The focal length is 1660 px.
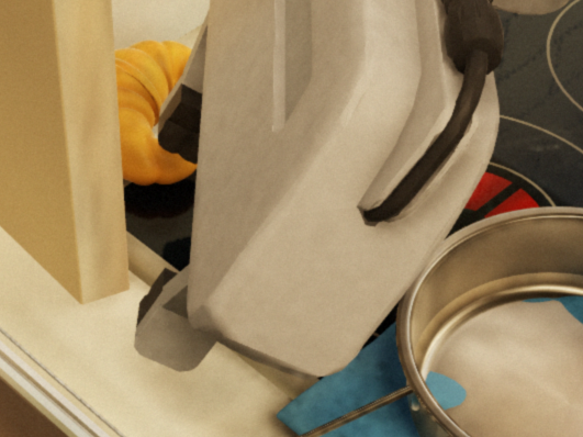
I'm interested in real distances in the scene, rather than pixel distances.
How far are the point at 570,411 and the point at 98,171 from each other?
5.66 inches

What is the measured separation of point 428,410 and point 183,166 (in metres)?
0.131

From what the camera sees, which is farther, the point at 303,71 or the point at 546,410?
the point at 546,410

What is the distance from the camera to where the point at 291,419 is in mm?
446

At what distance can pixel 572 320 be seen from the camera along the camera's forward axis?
0.477 metres

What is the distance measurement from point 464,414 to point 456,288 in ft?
0.126

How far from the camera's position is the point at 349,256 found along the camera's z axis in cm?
33.9

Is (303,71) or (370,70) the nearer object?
(370,70)

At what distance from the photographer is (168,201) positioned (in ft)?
1.683

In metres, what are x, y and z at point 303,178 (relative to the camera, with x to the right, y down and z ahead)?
(0.002, -0.008, 0.330)

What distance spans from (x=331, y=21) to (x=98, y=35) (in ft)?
0.294

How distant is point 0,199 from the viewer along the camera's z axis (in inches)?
19.59

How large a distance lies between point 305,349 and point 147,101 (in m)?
0.195

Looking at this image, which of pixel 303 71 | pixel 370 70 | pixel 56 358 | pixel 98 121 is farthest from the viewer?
pixel 56 358

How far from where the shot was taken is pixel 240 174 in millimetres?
362

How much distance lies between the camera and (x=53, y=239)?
48.0 cm

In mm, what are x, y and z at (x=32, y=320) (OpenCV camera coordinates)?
(-76, 30, 482)

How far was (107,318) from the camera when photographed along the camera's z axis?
484 millimetres

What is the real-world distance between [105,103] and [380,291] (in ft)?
0.407

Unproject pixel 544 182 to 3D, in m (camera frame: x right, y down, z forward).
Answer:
(0.079, -0.011, 0.525)

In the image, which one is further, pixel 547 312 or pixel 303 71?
pixel 547 312

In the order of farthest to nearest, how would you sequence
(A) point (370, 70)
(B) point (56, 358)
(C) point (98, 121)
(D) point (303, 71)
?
(B) point (56, 358) > (C) point (98, 121) > (D) point (303, 71) > (A) point (370, 70)

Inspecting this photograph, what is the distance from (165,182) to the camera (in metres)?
0.511
